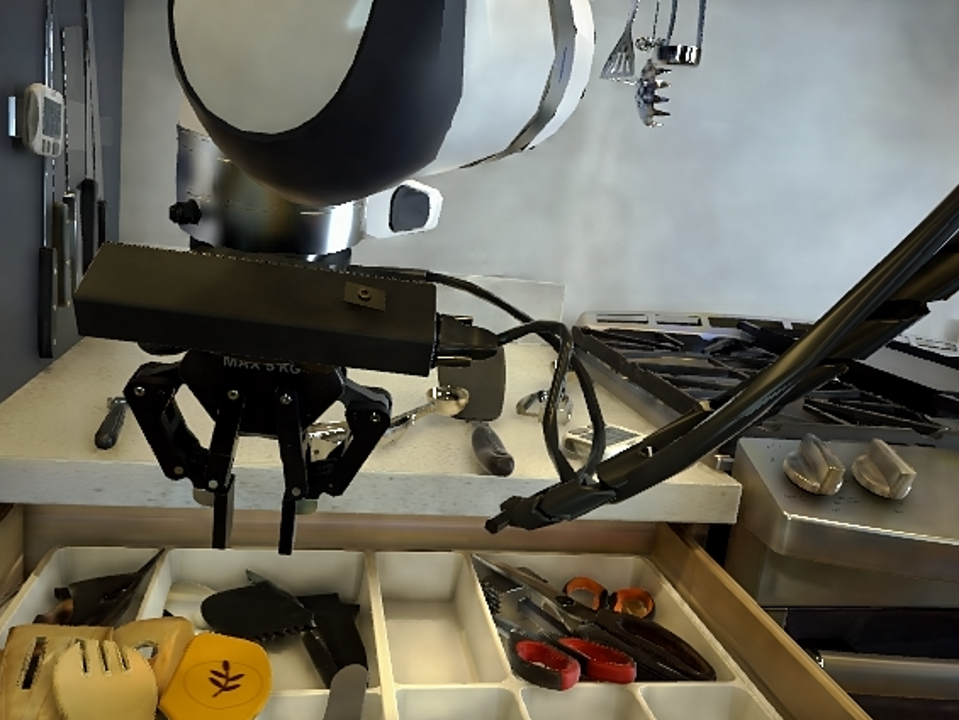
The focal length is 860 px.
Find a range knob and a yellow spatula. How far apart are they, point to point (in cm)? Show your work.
Range knob: pixel (895, 472), depth ≈ 76.3 cm
Yellow spatula: pixel (218, 669), depth ≈ 58.4 cm
Offset across the image ≈ 55.8 cm
Depth offset = 76.3 - 58.4 = 17.9 cm
Distance = √(offset across the image² + depth offset²) = √(55.8² + 17.9²) = 58.6 cm
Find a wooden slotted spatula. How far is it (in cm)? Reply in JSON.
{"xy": [121, 712], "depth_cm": 53.6}
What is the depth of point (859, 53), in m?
1.413
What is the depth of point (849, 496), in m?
0.770
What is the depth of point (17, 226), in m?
0.803
